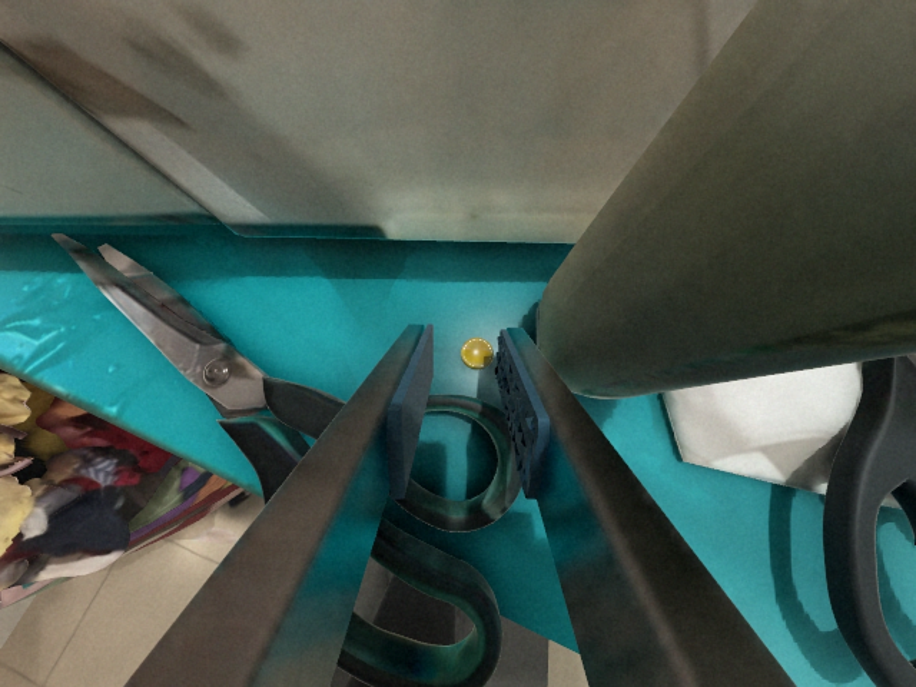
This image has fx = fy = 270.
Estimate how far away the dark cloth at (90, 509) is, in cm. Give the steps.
True span ~ 23.6 cm
Opposite edges: (80, 448), (101, 568)
Span in the image = sqrt((101 - 80)**2 + (568 - 448)**2) = 122 px
Distance from the camera = focal length * true span / span in the image = 270 * 23.6 / 122 = 52.2 cm
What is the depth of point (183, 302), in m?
0.118
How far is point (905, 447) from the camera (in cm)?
8.4
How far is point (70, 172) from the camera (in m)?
0.088
